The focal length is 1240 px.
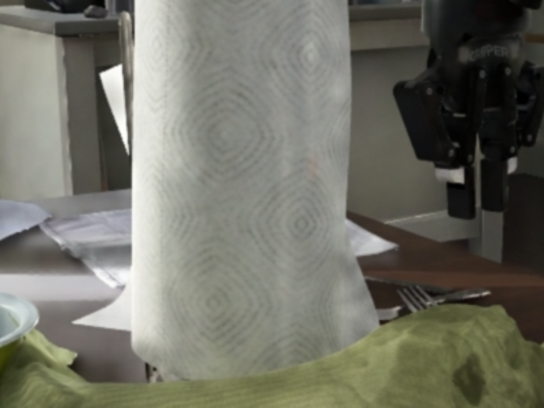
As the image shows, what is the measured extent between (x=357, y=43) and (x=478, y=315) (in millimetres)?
1865

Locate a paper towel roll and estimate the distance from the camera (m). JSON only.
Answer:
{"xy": [220, 188], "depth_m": 0.693}

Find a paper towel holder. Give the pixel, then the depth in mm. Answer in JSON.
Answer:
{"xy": [128, 44], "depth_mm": 752}

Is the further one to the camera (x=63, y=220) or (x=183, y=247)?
(x=63, y=220)

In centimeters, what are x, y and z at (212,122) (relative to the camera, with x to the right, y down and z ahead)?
(-3.3, -4.5, 69.0)

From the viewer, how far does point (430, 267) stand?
106.4 centimetres

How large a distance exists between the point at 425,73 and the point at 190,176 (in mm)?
204

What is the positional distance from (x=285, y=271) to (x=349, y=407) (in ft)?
0.432

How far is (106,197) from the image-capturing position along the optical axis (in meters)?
1.414

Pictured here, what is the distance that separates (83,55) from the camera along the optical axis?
7.365ft

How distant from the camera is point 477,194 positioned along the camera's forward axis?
268.6 cm

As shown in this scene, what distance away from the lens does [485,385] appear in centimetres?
61.8

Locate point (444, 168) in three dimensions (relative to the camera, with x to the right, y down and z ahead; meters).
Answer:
(0.117, -0.024, 0.838)

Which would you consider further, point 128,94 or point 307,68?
point 128,94

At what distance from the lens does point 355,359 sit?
627 millimetres

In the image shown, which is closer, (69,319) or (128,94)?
(128,94)

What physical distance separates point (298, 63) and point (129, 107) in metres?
0.114

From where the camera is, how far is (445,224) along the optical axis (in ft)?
8.697

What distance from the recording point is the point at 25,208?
1.295 metres
